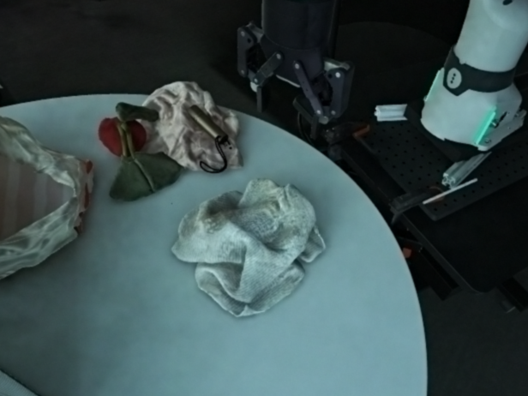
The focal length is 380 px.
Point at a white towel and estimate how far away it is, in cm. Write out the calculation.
Location: (213, 235)
Edge pixels: (197, 284), (308, 201)
Size in pixels = √((308 - 197)² + (284 - 201)²) = 139 px
Real size ≈ 20.8 cm
Depth = focal length · real size / size in pixels = 380 · 20.8 / 139 = 56.9 cm
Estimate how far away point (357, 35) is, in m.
1.50
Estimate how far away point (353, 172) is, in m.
1.47
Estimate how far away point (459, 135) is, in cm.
72.8
